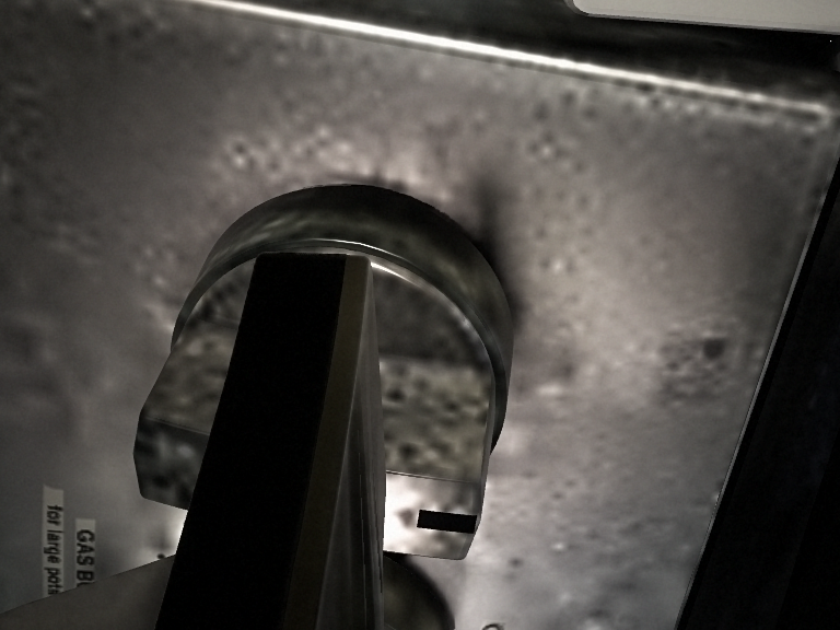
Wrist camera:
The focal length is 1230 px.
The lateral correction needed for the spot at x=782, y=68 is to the right.
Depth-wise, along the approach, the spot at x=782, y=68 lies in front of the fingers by 9.5 centimetres.
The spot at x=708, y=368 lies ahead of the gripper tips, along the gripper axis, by 8.9 centimetres.
